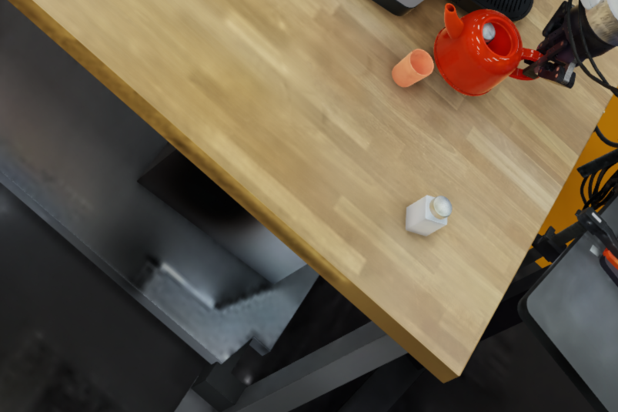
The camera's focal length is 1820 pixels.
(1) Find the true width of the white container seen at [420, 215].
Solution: 0.05 m
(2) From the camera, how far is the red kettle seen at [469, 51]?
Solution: 2.48 m
